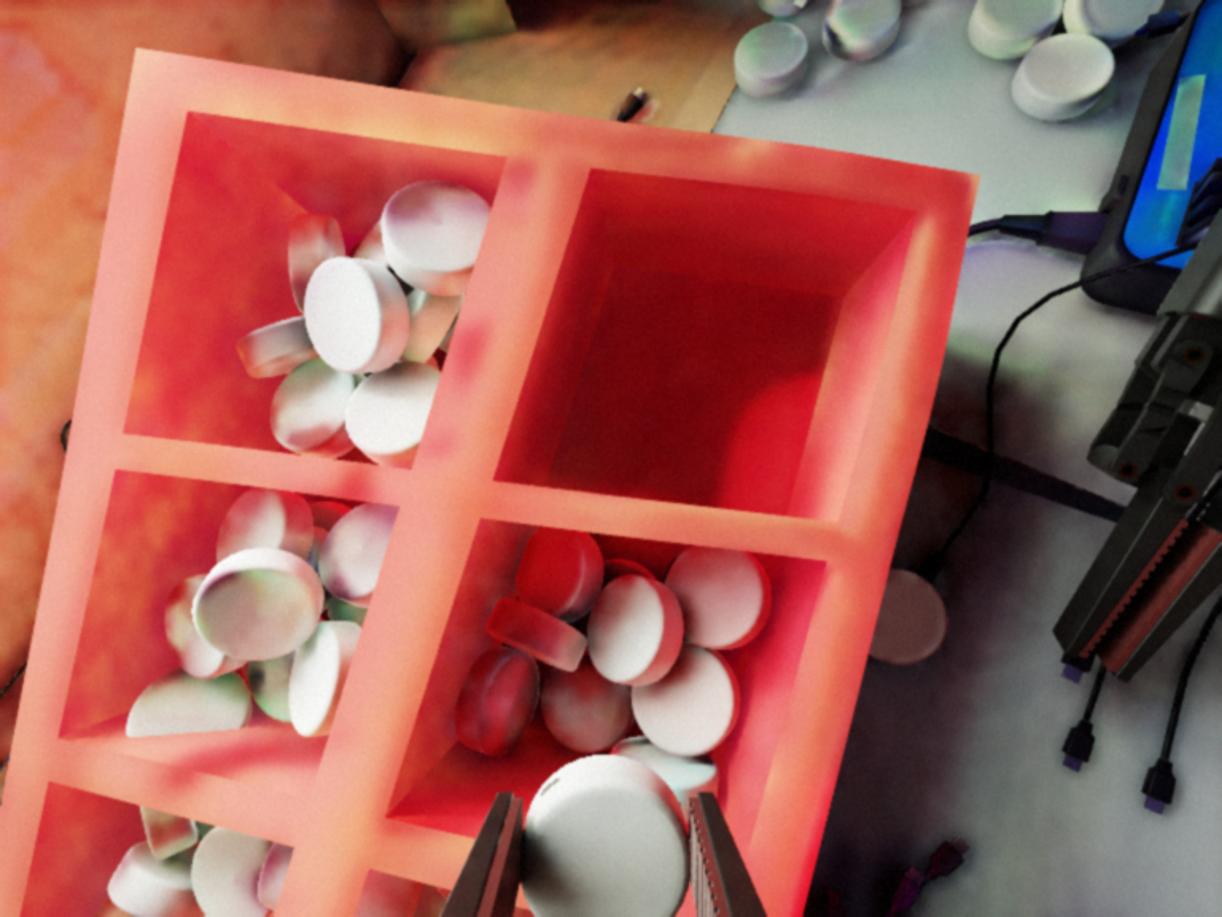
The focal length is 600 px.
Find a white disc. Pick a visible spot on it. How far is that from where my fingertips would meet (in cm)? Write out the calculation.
Where the fingertips would meet: at (605, 832), depth ≈ 17.6 cm
White disc: at (599, 827), depth ≈ 16.8 cm
Forward = object depth - fingertip depth = 16.8 - 17.6 = -0.8 cm
Right of the fingertips ≈ -0.2 cm
Down from the fingertips ≈ -0.6 cm
Straight-line distance = sqrt(forward^2 + right^2 + down^2) = sqrt((-0.8)^2 + (-0.2)^2 + (-0.6)^2) = 1.0 cm
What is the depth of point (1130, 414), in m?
0.254
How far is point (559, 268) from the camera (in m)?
0.241
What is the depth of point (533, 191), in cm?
24.2
